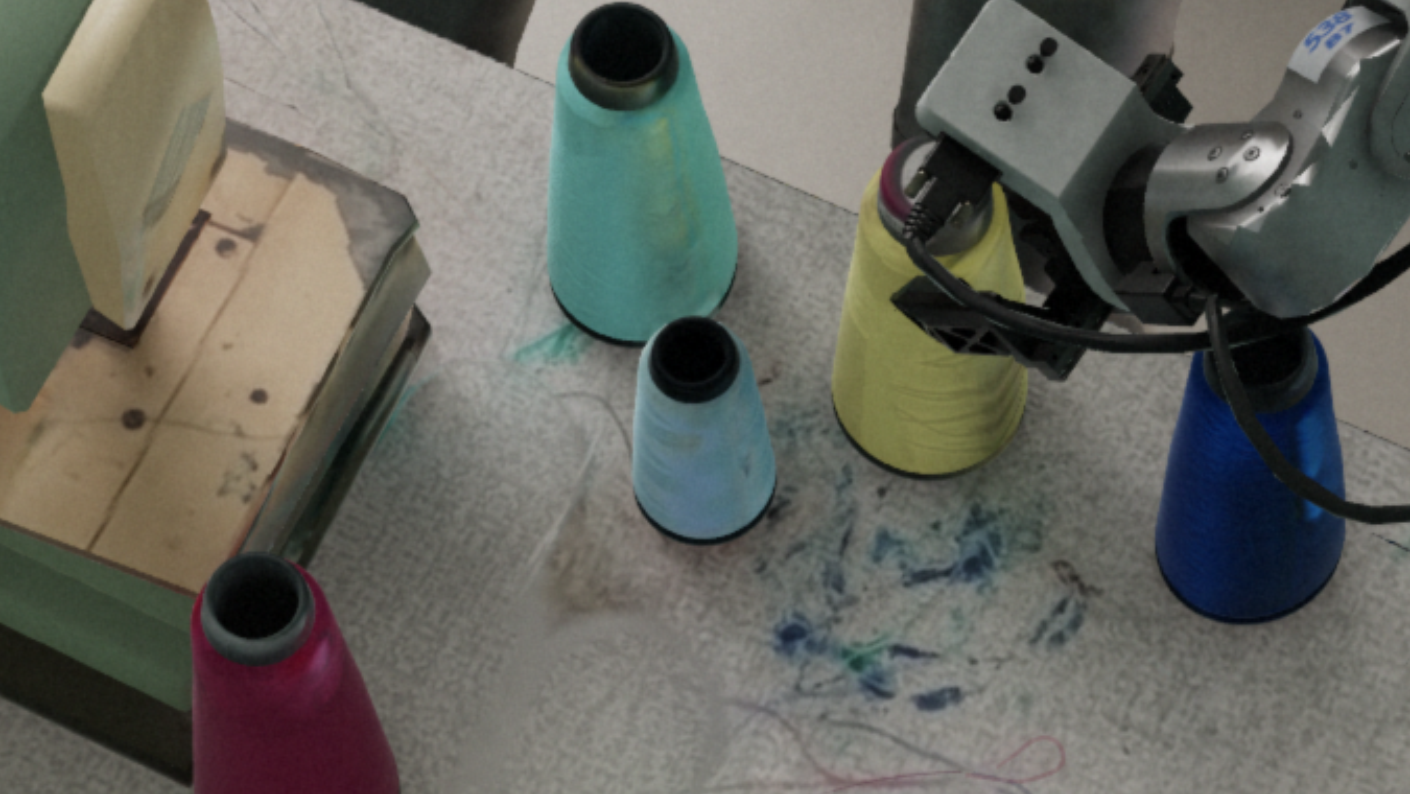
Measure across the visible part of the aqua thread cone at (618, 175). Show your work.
Real span ≈ 6.2 cm
Endpoints: (549, 175), (724, 175)
Span in the image = 724 - 549 = 175 px
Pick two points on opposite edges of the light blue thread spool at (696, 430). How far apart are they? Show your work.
Real span ≈ 4.6 cm
Endpoints: (633, 439), (766, 422)
Span in the image = √((766 - 633)² + (439 - 422)²) = 134 px
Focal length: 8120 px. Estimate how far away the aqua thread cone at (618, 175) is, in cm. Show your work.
Distance from the camera = focal length × real span / span in the image = 8120 × 6.2 / 175 = 287.7 cm
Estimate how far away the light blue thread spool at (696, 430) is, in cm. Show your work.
Distance from the camera = focal length × real span / span in the image = 8120 × 4.6 / 134 = 278.7 cm
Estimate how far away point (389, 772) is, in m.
2.79
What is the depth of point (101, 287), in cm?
269.3
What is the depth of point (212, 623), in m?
2.66
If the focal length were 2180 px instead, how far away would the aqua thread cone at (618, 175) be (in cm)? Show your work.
Distance from the camera = focal length × real span / span in the image = 2180 × 6.2 / 175 = 77.2 cm
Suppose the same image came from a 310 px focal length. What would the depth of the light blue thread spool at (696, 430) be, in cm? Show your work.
Distance from the camera = focal length × real span / span in the image = 310 × 4.6 / 134 = 10.6 cm
